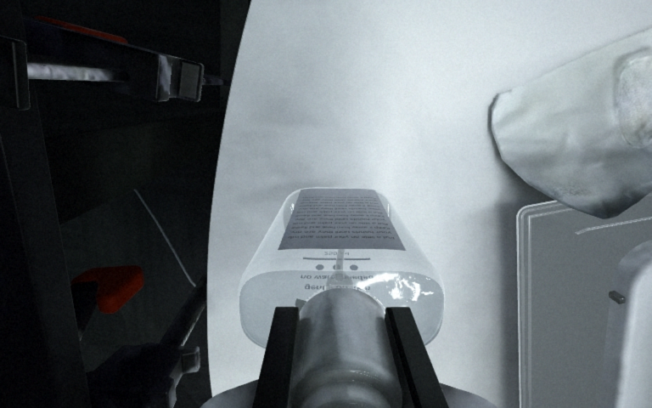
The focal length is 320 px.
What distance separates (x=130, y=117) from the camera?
433 millimetres

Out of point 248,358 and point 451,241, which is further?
point 248,358

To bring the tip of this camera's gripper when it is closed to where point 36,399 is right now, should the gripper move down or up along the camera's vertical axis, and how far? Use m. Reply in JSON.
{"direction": "down", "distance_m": 0.053}

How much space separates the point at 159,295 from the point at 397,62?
1223 millimetres

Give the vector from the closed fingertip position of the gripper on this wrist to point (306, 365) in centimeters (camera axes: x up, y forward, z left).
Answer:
(0.3, -2.3, 0.9)

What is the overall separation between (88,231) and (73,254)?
0.115 metres

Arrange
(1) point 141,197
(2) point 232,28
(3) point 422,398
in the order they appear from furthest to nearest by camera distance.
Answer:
1. (1) point 141,197
2. (2) point 232,28
3. (3) point 422,398

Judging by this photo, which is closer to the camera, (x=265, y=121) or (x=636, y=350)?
(x=636, y=350)

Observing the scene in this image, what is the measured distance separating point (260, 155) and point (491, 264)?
0.223 m

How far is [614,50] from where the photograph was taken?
0.226 metres

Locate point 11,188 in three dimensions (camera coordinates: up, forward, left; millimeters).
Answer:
(6, 114, 113)

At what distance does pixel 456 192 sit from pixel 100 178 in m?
0.352

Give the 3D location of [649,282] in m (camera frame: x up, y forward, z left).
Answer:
(-0.037, 0.149, -0.152)

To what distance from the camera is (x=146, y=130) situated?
40.8cm

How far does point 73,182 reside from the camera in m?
0.296

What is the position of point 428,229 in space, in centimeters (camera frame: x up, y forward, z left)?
(-2.2, 27.3, -8.8)

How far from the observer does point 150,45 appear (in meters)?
0.894

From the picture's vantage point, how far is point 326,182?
260mm

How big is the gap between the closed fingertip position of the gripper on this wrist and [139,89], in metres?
0.137

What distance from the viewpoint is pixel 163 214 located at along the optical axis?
1059 millimetres

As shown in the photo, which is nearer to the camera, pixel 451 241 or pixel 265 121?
pixel 265 121

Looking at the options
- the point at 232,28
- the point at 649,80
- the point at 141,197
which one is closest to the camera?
the point at 649,80

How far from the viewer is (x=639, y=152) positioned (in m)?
0.240

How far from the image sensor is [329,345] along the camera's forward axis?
0.244ft

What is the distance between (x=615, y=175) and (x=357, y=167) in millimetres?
186

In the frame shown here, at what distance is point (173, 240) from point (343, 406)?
1156mm

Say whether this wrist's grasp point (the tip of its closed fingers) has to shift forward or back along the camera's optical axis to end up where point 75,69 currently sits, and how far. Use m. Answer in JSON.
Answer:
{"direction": "forward", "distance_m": 0.017}
